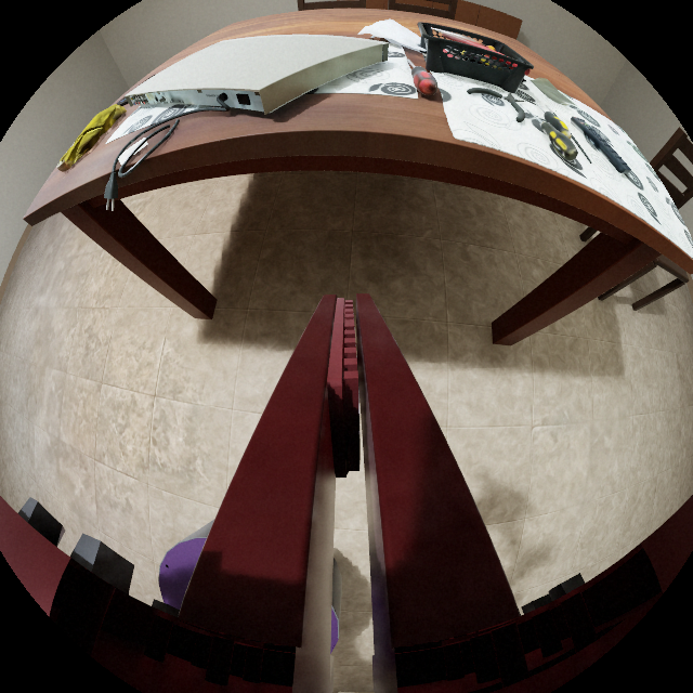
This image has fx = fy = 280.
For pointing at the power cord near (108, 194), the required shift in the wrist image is up.
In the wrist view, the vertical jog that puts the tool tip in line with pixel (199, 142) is 145 mm up.
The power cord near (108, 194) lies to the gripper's left.
